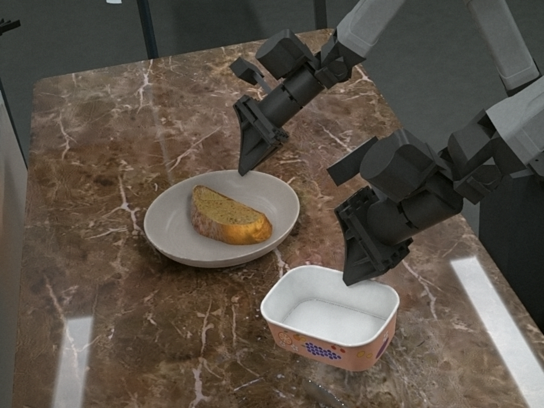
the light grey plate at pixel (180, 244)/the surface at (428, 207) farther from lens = light grey plate at pixel (180, 244)
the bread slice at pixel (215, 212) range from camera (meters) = 1.42
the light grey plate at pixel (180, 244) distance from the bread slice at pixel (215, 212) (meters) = 0.07
